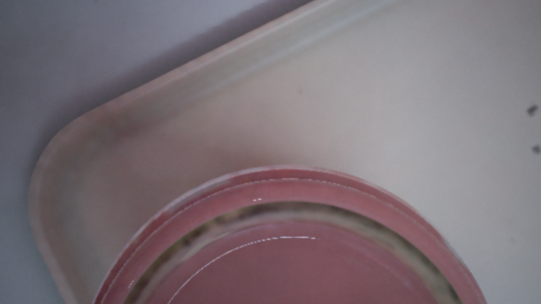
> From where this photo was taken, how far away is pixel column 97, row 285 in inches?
From the lens, pixel column 97, row 285 is about 9.1 inches away.
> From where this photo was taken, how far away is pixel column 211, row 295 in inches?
From the lens, pixel column 211, row 295 is about 4.7 inches away.
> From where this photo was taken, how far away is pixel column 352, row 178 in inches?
From the lens, pixel column 352, row 178 is about 5.0 inches away.
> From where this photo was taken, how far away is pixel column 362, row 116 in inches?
From the lens, pixel column 362, row 116 is about 9.3 inches away.
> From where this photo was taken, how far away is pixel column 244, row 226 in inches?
From the lens, pixel column 244, row 226 is about 4.6 inches away.
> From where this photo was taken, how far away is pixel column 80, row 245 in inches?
From the lens, pixel column 80, row 245 is about 9.1 inches away.
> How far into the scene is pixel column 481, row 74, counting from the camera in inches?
The depth of pixel column 481, row 74 is 9.4 inches.
